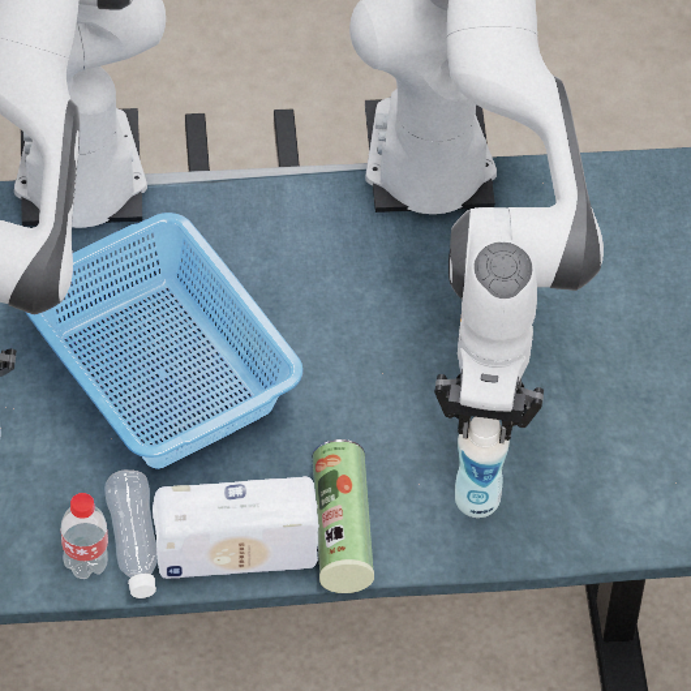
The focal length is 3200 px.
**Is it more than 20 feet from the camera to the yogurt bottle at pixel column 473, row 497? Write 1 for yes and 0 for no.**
0

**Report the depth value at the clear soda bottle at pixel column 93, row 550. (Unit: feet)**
Roughly 13.5 feet.

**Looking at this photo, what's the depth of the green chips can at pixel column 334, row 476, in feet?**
Roughly 13.7 feet.

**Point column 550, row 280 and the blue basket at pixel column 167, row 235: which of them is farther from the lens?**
The blue basket at pixel column 167, row 235.

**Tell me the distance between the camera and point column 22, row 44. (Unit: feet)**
Roughly 12.5 feet.

